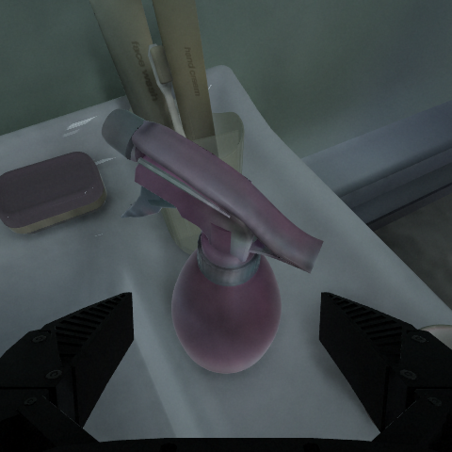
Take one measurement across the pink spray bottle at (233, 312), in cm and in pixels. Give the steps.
Actual size: about 7.2 cm
Edge pixels: (171, 306), (280, 318)
Apparent size = sqrt((280 - 171)^2 + (318 - 306)^2) = 110 px
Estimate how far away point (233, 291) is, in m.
0.154
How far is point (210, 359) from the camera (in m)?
0.201
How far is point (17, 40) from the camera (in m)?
0.353
